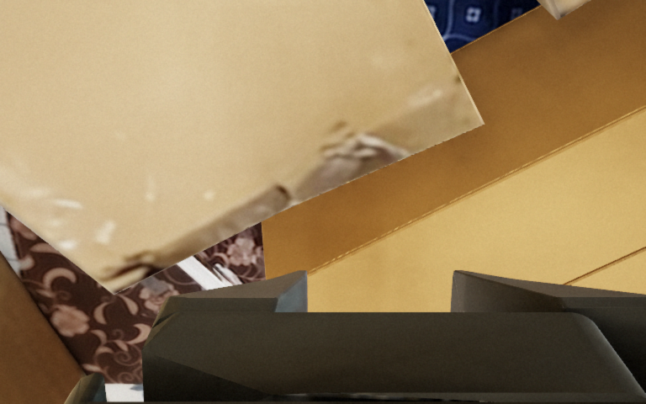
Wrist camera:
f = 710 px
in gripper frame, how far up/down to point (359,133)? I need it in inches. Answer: 0.6 inches up
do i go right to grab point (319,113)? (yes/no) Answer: no
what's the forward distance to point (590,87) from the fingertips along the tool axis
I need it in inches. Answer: about 6.0 inches
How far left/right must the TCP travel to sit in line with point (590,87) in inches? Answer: 4.2 inches right
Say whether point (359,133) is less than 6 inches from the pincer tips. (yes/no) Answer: yes
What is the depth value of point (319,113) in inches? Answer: about 11.3 inches
